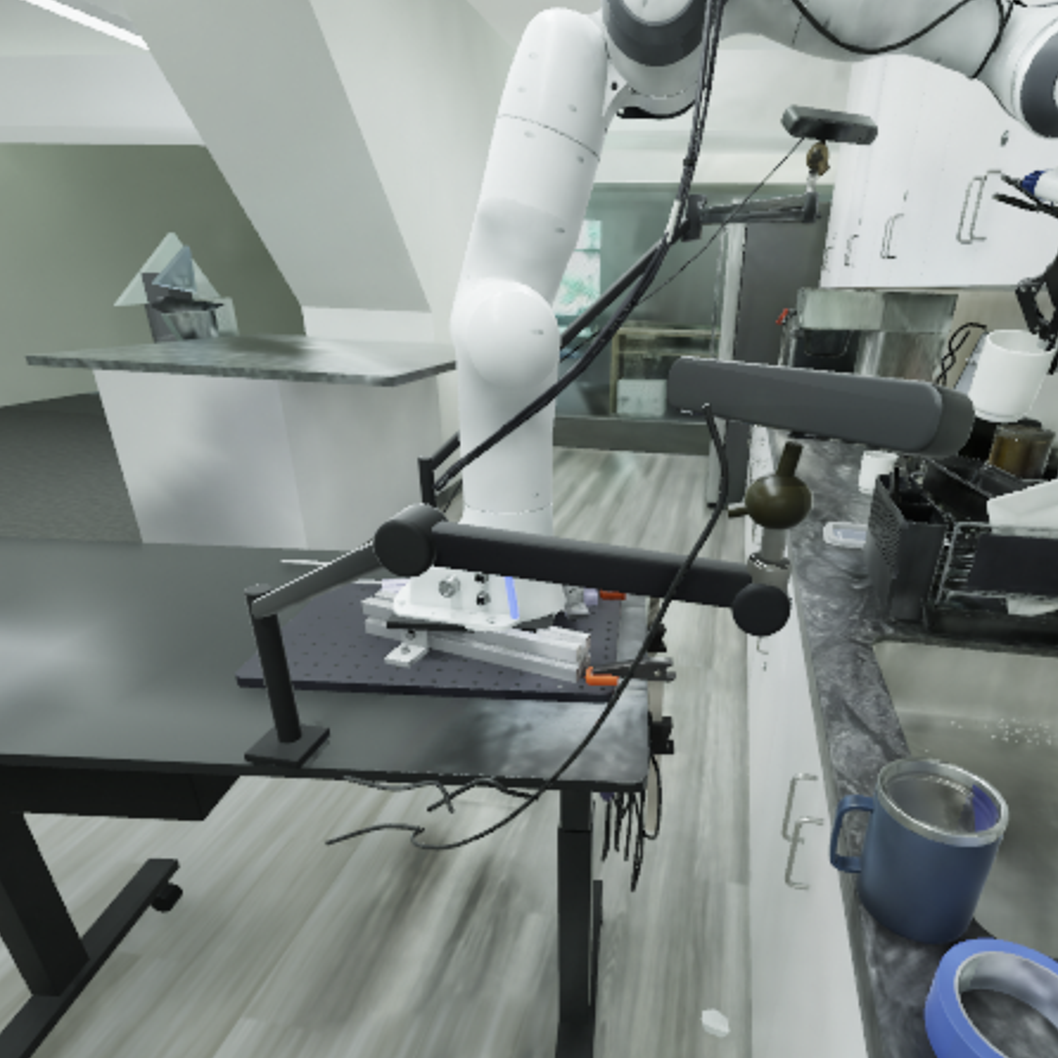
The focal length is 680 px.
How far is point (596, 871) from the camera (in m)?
1.694
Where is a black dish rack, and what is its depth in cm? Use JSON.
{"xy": [978, 587], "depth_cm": 93.6}
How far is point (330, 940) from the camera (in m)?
1.494
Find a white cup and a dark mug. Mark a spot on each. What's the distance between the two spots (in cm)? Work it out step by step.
White cup: at (992, 399), depth ≈ 83.9 cm
Dark mug: at (912, 800), depth ≈ 54.8 cm
Gap across the image ≈ 47.4 cm
Depth gap = 83.9 - 54.8 = 29.1 cm
Straight-line distance = √(gap across the image² + depth gap²) = √(47.4² + 29.1²) = 55.6 cm
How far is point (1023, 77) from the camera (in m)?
0.635
